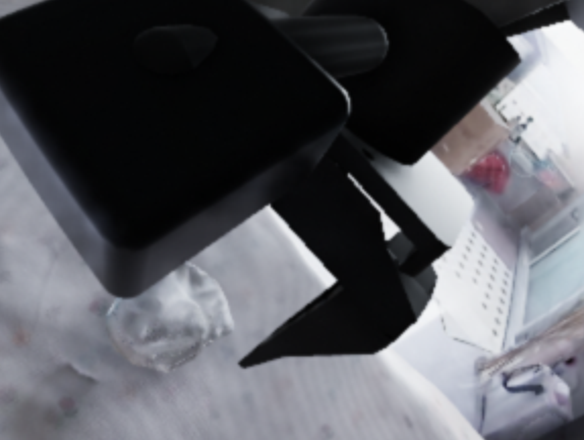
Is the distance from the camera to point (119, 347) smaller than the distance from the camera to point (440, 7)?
No
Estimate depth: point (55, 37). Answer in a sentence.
Seen from the camera, point (55, 37) lies at a depth of 5.5 centimeters.
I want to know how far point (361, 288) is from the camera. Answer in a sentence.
The camera is separated from point (361, 288) by 12.2 centimeters.
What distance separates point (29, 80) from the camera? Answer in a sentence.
From where the picture was taken, point (29, 80) is about 5.1 centimeters away.
